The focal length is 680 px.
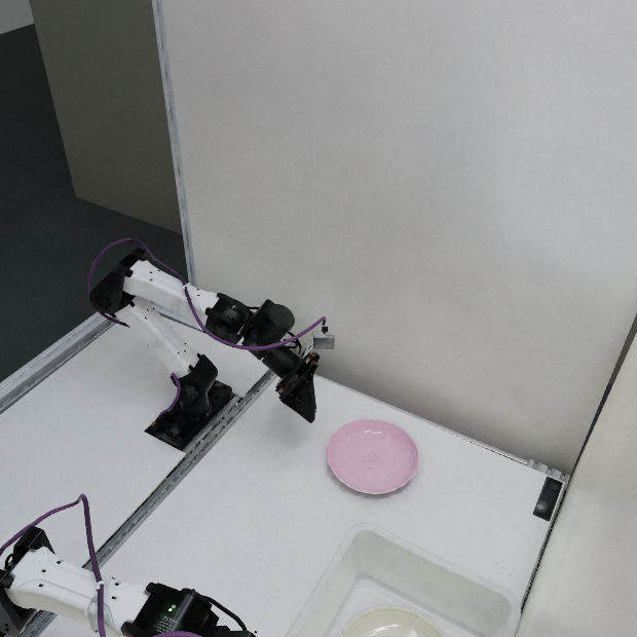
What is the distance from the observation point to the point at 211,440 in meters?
1.549

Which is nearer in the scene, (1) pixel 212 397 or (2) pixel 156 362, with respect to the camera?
(1) pixel 212 397

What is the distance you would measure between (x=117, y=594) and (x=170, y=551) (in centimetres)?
52.4

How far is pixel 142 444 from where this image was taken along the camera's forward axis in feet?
4.926

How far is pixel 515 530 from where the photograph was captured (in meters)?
1.355

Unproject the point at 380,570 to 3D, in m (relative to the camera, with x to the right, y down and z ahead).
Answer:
(0.113, 0.459, 1.238)

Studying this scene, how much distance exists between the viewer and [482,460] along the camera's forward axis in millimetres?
1489

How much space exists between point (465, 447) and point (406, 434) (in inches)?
5.45

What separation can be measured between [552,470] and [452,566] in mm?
450

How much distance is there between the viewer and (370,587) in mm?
1255

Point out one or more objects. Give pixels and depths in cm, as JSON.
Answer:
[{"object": "pink round plate", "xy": [369, 456], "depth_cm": 148.8}]

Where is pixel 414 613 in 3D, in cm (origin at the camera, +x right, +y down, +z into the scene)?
(16.7, 51.4, 118.6)

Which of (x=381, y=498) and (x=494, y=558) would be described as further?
(x=381, y=498)

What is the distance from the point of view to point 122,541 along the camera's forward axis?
4.389 feet

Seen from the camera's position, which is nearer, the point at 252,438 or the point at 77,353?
the point at 252,438

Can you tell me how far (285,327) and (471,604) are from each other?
58.5 centimetres

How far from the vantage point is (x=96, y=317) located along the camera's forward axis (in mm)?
1836

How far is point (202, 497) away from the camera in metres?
1.405
